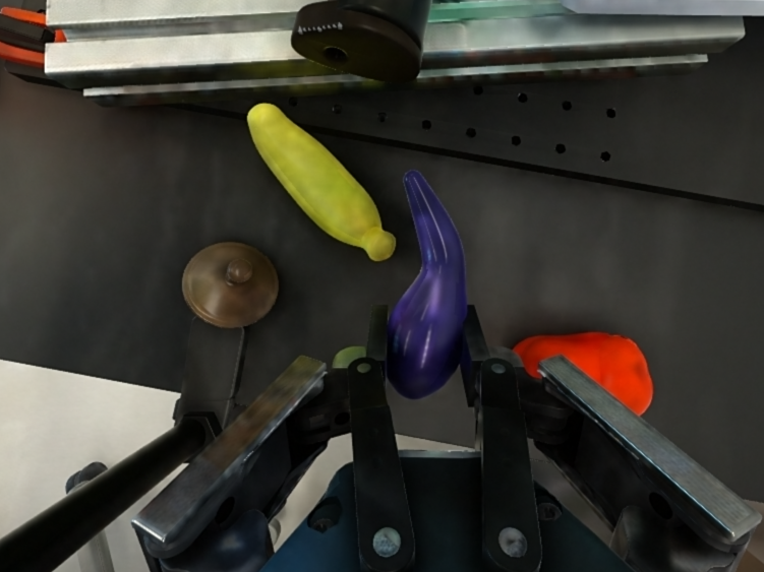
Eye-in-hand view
* **nearer of the purple eggplant located at <431, 356> and the yellow banana located at <328, 177>:** The purple eggplant
* **the yellow banana located at <328, 177> real-world length:** 3.8 inches
* **the yellow banana located at <328, 177> width (real):** 1.2 inches
